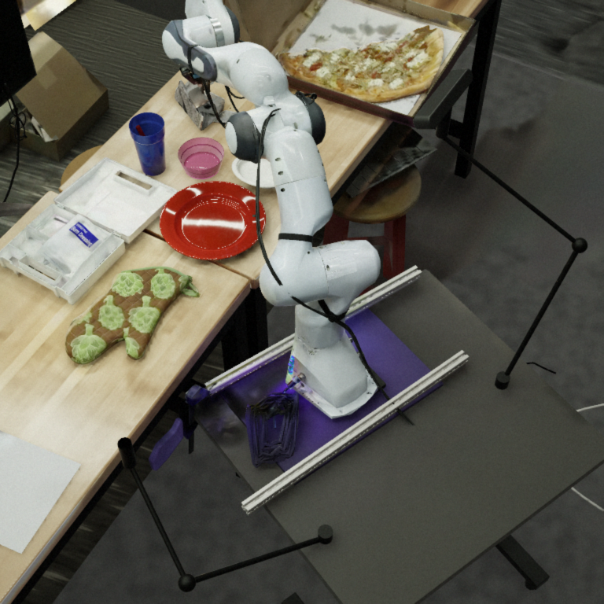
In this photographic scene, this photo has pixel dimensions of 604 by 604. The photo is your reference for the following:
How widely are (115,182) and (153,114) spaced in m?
0.202

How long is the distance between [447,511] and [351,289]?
0.532m

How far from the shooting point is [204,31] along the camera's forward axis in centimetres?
234.1

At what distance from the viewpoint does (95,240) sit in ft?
7.911

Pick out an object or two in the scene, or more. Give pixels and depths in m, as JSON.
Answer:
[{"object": "pink bowl", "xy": [193, 161], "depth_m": 2.617}, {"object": "white open case", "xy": [100, 202], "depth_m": 2.523}, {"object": "red plate", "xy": [200, 223], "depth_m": 2.484}]

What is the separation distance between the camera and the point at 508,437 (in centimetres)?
228.8

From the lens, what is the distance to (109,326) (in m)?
2.259

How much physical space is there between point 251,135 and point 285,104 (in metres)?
0.109

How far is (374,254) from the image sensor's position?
81.94 inches

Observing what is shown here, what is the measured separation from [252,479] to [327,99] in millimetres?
1107

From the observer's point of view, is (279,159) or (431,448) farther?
(431,448)

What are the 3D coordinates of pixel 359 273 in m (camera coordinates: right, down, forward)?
(0.119, -0.059, 2.066)

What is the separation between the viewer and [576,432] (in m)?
2.298

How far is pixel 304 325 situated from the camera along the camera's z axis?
2.174 metres

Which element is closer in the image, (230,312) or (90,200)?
(230,312)

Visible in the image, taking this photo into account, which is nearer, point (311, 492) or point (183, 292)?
point (311, 492)

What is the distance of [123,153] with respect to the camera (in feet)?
8.665

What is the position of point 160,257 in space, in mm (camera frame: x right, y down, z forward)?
(-340, -107, 2424)
